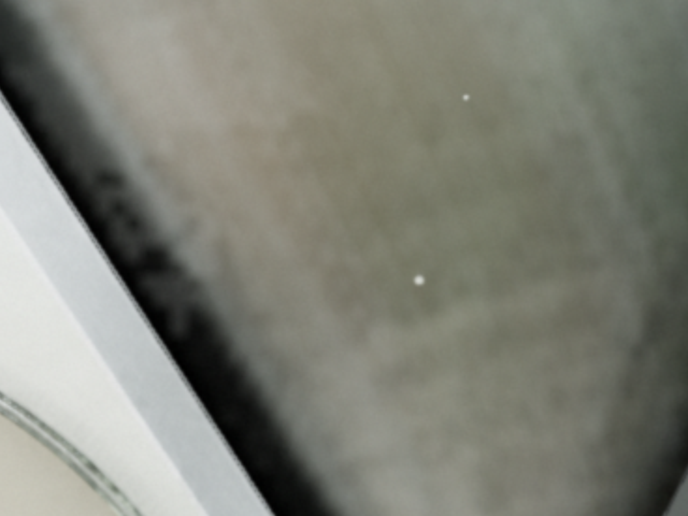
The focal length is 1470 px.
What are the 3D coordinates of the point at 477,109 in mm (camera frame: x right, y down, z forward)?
(36, -40, 395)

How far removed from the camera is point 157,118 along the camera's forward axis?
1.362ft

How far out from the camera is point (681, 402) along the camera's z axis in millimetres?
425

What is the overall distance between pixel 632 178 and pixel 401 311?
0.261ft

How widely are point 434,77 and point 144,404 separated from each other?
0.383 feet

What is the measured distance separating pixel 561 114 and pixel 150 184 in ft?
0.388

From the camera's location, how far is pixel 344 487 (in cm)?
46.2

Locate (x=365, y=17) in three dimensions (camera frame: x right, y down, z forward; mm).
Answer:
(6, -63, 389)

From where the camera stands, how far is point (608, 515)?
44.9 cm

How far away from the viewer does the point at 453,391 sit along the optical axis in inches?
17.25

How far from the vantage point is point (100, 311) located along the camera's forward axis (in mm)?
400

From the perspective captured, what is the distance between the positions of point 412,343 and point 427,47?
0.091 m

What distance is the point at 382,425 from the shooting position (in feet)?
1.472

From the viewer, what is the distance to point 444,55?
39.0 centimetres

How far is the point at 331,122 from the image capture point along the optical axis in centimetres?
40.5

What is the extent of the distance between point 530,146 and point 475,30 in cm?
3.5

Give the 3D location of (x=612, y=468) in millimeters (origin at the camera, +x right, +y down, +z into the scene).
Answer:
(81, 64, 440)
